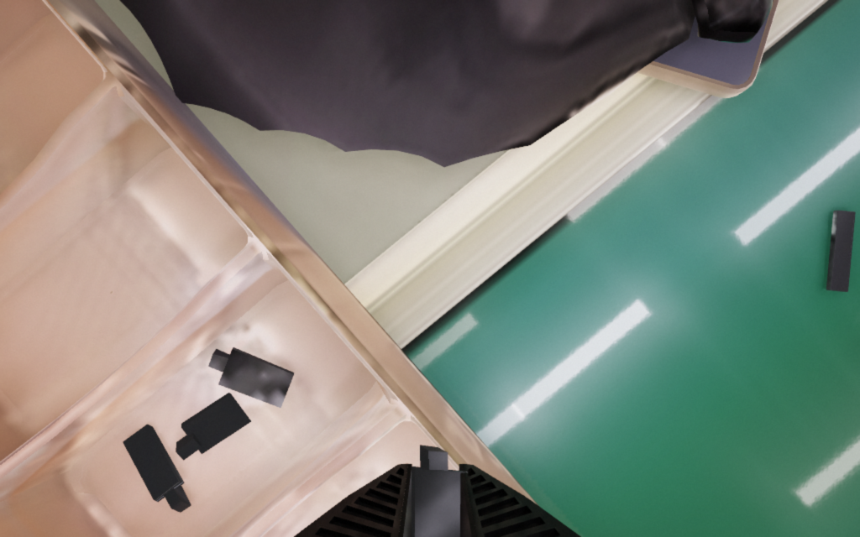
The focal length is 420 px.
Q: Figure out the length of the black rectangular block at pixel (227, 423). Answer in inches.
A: close to 1.3 inches
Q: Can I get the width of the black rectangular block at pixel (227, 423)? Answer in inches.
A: 0.7 inches or so.
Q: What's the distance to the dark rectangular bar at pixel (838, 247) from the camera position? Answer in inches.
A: Around 8.0 inches.
